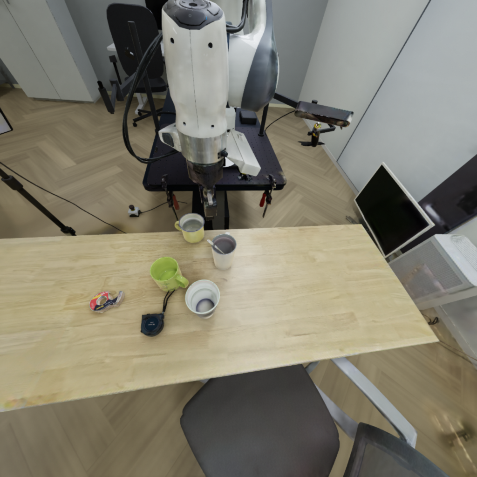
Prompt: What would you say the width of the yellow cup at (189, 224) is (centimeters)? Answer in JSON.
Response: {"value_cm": 10.4}

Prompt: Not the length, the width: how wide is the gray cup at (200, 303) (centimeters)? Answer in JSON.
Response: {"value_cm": 9.1}

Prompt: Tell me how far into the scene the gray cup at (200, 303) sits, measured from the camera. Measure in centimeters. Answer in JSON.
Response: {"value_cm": 59.3}

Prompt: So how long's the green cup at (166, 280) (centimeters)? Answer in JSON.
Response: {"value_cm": 12.2}

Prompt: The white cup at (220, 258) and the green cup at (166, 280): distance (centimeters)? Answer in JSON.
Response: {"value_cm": 17.6}

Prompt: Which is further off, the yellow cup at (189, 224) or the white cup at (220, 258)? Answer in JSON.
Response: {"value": "yellow cup"}

